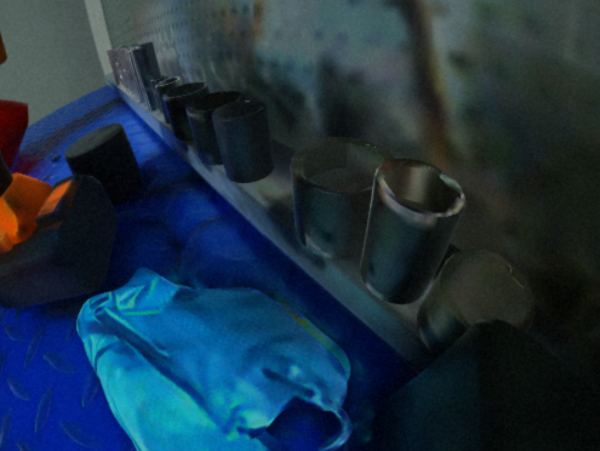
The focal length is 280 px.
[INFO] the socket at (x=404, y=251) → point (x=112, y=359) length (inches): 4.9
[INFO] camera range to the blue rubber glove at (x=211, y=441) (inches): 3.0
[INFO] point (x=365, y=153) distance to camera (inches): 4.3
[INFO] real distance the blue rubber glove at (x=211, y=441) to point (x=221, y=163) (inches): 5.7
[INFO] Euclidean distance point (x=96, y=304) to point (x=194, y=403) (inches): 3.0
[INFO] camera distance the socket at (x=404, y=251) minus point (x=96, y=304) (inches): -1.5
